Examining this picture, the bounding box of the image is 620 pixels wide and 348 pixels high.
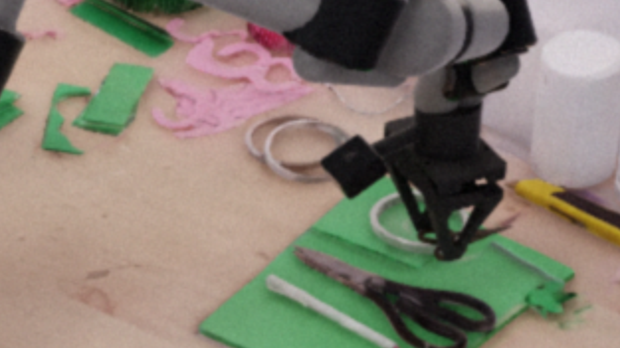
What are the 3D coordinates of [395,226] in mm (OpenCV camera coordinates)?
(74, 46, 3572)

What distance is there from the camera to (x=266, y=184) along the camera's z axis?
3.630 metres

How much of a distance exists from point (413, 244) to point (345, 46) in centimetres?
54.4

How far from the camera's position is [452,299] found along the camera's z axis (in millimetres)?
3478

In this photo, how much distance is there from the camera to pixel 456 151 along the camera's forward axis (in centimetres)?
340.5

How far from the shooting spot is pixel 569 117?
361.6 centimetres

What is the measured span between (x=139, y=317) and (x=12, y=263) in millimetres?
130

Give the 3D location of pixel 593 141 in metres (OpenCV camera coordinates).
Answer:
(0.251, -0.029, 3.633)

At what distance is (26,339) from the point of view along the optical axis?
11.190 ft

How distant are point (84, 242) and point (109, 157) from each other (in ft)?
0.451

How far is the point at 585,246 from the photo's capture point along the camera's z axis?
358.4cm

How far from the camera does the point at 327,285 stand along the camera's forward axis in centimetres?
349.5

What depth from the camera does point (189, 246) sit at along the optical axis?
139.44 inches
